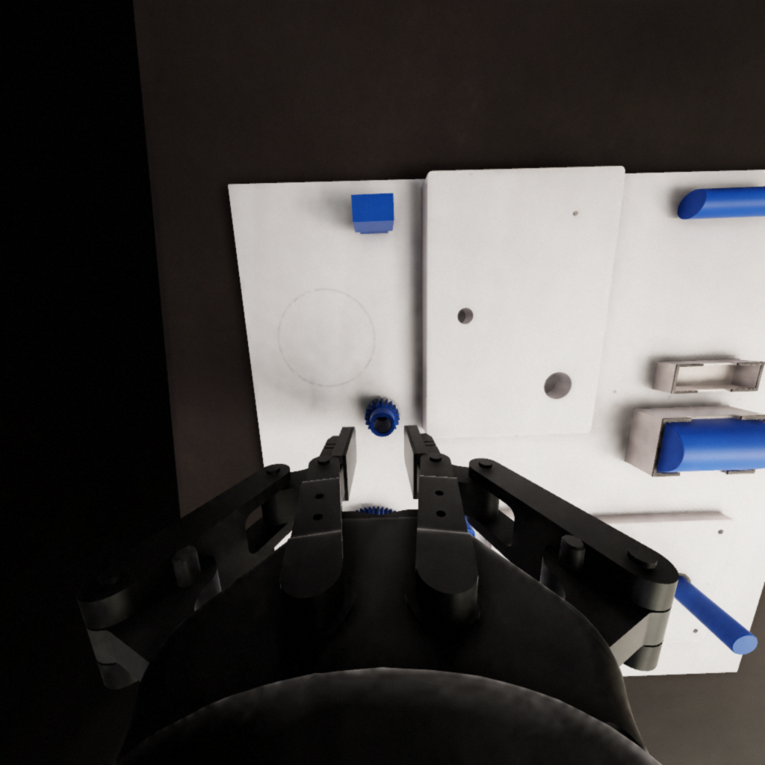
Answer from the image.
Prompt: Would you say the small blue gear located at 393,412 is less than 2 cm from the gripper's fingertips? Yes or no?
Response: No

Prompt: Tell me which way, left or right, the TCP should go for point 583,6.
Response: Right

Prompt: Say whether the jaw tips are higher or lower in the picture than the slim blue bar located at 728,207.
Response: Lower

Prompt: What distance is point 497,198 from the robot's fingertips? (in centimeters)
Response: About 14.8 cm

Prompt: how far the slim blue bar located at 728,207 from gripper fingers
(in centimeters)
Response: About 23.1 cm

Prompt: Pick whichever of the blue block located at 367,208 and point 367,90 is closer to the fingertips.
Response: The blue block located at 367,208

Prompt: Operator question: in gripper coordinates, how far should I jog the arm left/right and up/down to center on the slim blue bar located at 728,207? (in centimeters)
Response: Right: 19.1 cm and up: 12.8 cm

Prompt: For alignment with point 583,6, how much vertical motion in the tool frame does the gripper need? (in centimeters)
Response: Up: 23.3 cm

